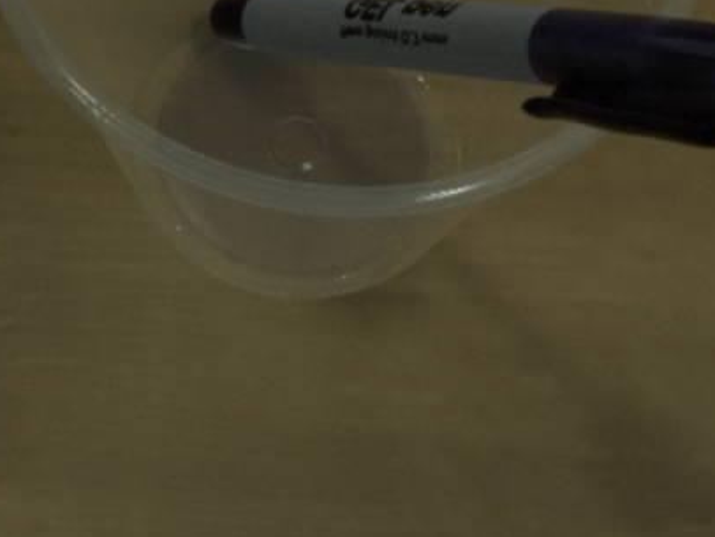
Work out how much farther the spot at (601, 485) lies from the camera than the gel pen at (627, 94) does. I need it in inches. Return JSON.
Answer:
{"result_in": 2.8}
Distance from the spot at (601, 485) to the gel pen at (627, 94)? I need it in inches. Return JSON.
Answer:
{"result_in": 3.6}
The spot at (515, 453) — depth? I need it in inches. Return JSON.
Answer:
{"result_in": 14.9}
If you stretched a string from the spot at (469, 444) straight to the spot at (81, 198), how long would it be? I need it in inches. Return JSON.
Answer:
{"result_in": 2.9}
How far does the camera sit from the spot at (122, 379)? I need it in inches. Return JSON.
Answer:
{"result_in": 14.8}
